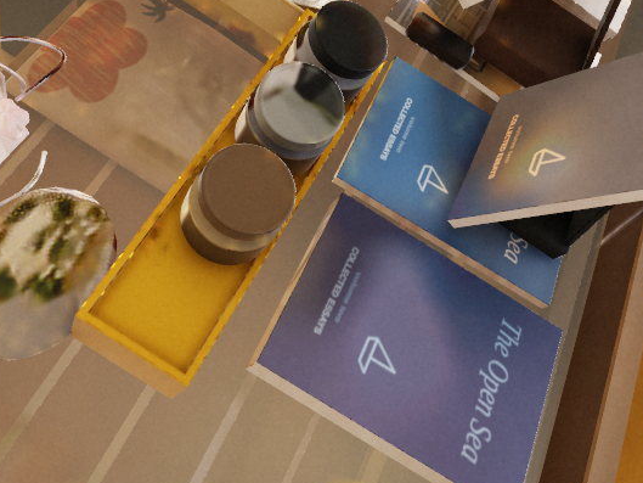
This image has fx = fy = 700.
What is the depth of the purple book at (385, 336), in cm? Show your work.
Actual size ≈ 20.4 cm
Endpoints: (291, 279), (537, 428)
Size in pixels = √((537 − 291)² + (428 − 279)²) = 288 px
Depth = focal length × actual size / size in pixels = 700 × 20.4 / 288 = 49.6 cm
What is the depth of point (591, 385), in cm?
54.6
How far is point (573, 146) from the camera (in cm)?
49.7
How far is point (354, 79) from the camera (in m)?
0.495
